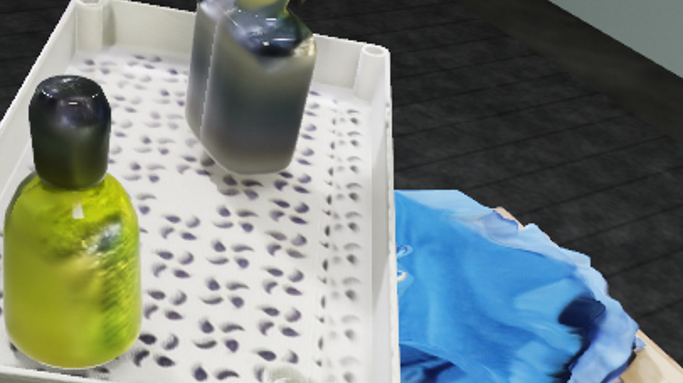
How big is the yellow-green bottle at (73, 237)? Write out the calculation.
Physical size ≈ 10.0 cm
Endpoints: (73, 75), (73, 369)
Size in pixels = 369 - 75 = 294 px
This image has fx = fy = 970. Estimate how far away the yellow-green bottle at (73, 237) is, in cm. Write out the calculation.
Distance = focal length × physical size / size in pixels = 970 × 10.0 / 294 = 33.0 cm
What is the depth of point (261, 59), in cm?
39.7
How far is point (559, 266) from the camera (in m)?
0.744
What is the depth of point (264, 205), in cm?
44.3
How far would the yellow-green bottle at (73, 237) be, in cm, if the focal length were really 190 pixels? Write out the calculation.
Distance = focal length × physical size / size in pixels = 190 × 10.0 / 294 = 6.5 cm
